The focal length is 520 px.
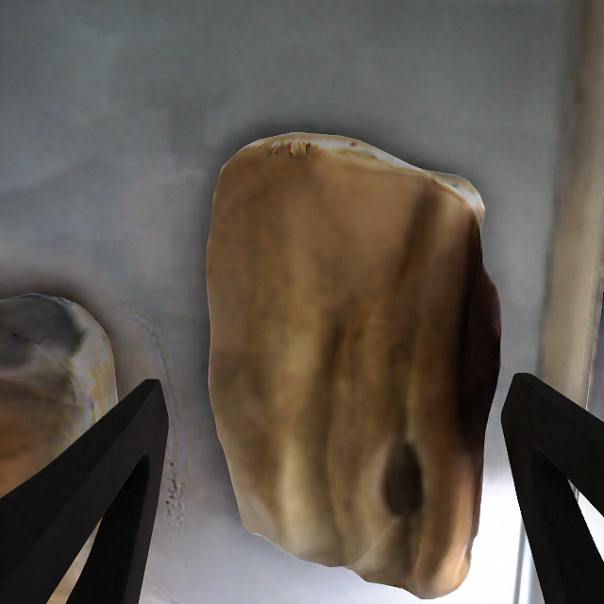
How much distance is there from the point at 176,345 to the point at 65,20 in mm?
83

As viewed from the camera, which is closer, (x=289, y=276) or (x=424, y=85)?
(x=289, y=276)

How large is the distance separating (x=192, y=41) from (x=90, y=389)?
85mm

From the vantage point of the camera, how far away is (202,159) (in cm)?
12.8

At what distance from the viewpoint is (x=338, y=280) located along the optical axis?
0.10 metres

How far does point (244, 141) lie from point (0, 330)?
73 millimetres

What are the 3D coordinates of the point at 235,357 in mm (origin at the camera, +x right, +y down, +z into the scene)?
(-14, 12, 109)

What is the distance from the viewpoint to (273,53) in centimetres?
12.3

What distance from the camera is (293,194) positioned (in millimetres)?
101

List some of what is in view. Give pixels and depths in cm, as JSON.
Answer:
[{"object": "bun", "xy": [315, 342], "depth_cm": 10.9}]

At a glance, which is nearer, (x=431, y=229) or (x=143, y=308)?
(x=431, y=229)

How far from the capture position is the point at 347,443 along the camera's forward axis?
4.35 inches

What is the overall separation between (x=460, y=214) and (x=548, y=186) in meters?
0.04

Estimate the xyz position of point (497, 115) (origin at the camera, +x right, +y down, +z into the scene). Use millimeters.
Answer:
(48, -45, 126)

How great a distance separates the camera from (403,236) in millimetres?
107

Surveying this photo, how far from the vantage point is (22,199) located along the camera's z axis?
0.428 ft

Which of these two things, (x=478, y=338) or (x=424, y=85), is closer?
(x=478, y=338)

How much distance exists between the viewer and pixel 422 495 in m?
0.12
